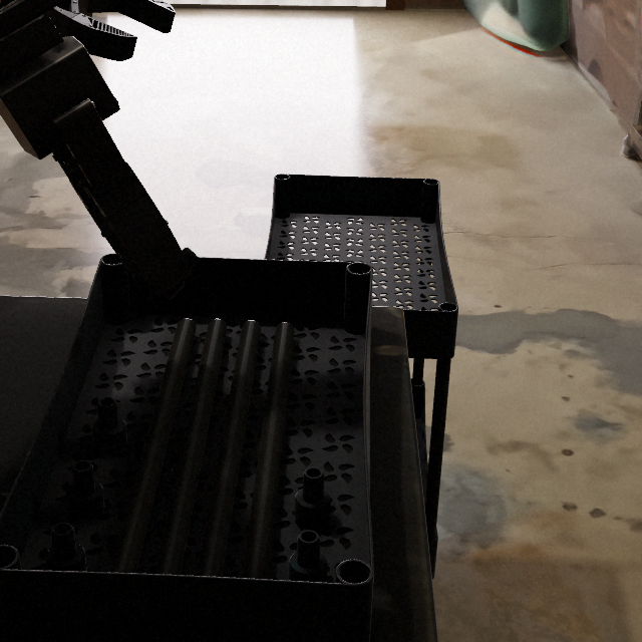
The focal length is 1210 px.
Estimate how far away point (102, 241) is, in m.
2.691
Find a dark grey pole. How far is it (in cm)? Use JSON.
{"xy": [237, 397], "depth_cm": 75.1}
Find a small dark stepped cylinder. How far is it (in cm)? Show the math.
Location: (80, 508)
Edges: (81, 460), (87, 519)
Size in the image = √((87 − 81)² + (519 − 460)²) = 59 px
Actual size ≈ 3.3 cm
Depth = focal length × actual size ÷ size in the image = 1210 × 3.3 ÷ 59 = 67.7 cm
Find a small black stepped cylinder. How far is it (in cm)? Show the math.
Location: (104, 433)
Edges: (109, 397), (109, 453)
Size in the image = 453 − 397 = 56 px
Actual size ≈ 3.4 cm
Depth = focal length × actual size ÷ size in the image = 1210 × 3.4 ÷ 56 = 73.5 cm
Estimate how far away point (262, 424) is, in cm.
75.1
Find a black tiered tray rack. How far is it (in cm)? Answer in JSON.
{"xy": [391, 193], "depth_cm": 138.2}
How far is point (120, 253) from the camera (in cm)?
73.4
